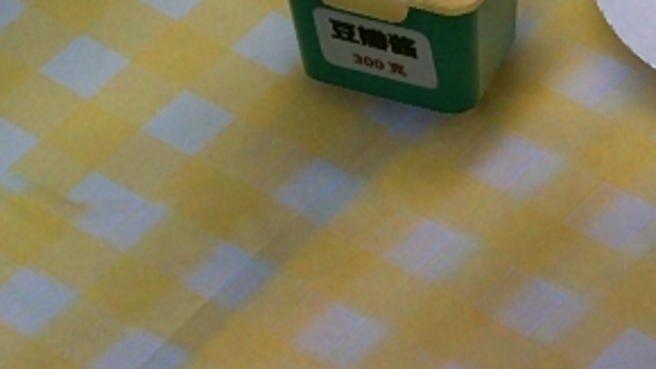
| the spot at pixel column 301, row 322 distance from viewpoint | 1.86 m |
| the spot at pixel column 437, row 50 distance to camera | 1.90 m |
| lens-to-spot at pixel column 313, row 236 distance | 1.89 m |
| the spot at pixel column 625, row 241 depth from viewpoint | 1.88 m |
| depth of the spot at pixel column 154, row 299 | 1.87 m |
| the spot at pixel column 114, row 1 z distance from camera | 1.99 m |
